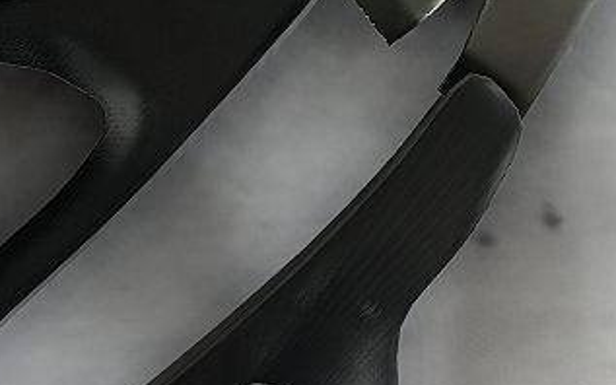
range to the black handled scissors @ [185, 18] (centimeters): 8.4
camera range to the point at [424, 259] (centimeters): 8.6
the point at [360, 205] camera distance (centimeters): 8.6
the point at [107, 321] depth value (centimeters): 10.2
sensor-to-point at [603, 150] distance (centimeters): 9.4
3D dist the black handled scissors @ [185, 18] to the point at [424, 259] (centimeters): 3.1
